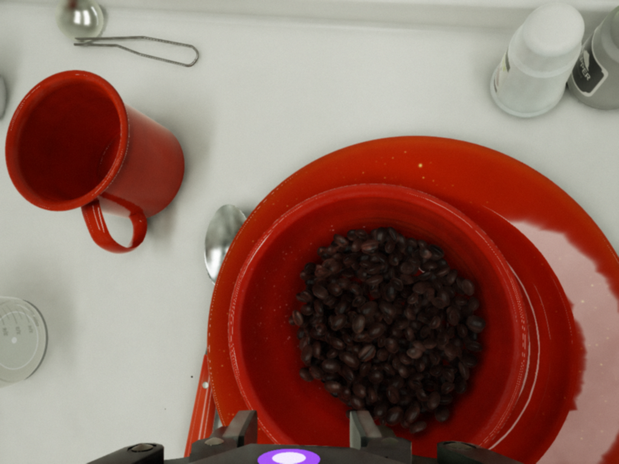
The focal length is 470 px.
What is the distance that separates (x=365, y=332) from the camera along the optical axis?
11.35 inches

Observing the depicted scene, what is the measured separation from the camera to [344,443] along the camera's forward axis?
10.64 inches

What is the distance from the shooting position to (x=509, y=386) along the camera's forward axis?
0.773 feet

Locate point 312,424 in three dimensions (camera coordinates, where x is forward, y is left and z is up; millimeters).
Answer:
(278, -2, -114)

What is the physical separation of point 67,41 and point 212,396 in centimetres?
32.1

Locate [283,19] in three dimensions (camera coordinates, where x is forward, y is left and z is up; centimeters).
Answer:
(35.1, 2.0, 16.0)

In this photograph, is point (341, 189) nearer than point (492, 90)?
Yes

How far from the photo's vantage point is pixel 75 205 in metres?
0.28

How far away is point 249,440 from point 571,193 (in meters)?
0.24

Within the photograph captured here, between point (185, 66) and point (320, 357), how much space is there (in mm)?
246

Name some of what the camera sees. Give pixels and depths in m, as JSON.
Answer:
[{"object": "small silver spoon", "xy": [78, 25], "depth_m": 0.396}, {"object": "coffee beans", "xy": [367, 332], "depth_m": 0.287}, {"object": "red mug", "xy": [46, 146], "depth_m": 0.325}]

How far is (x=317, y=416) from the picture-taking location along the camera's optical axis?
28.5 centimetres

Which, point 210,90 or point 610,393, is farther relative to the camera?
point 210,90

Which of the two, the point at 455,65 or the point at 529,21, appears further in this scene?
the point at 455,65

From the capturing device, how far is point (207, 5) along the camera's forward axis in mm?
358

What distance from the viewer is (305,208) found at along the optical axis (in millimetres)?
273

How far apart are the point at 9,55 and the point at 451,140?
391mm

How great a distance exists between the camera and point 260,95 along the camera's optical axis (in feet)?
1.15
